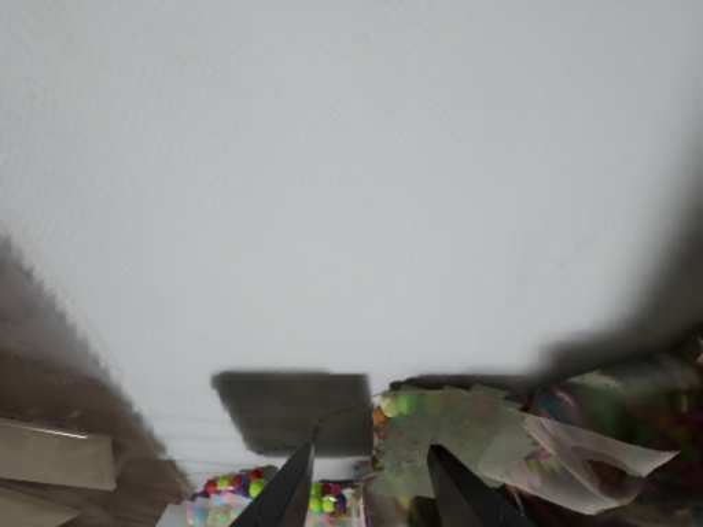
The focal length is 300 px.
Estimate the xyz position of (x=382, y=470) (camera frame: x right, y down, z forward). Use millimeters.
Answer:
(14, 92, 133)

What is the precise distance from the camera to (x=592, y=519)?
12.4cm

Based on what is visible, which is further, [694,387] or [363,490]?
[363,490]

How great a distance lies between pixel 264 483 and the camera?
15.1cm

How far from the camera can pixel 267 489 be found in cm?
9.0

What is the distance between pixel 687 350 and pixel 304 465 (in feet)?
0.457

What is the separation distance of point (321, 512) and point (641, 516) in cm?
14.0

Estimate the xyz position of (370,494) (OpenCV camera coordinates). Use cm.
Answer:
(1.0, 12.2, 15.7)

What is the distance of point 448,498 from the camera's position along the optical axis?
0.098 m

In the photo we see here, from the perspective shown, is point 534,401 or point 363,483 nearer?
point 534,401

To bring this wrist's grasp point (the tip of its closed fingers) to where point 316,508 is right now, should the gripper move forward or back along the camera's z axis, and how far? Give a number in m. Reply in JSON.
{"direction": "forward", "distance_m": 0.034}

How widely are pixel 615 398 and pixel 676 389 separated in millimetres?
18

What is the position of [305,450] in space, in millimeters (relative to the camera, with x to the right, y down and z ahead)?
(-17, 70, 111)

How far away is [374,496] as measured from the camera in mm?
155

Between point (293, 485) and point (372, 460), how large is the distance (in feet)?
0.180

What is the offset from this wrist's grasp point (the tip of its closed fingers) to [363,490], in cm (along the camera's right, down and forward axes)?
(-0.1, 4.9, 4.2)

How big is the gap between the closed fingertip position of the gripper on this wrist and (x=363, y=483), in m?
0.065

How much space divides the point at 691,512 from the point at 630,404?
0.045 metres

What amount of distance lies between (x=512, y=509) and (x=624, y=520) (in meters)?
0.086

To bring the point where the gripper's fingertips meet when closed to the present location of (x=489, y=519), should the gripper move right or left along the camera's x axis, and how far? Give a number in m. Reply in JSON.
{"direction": "right", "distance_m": 0.028}

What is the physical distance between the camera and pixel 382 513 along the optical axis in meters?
0.148

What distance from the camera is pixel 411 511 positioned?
0.469 feet

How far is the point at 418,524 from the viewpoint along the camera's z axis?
0.140 meters

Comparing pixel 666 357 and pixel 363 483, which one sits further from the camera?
pixel 363 483

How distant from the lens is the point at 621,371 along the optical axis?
110mm
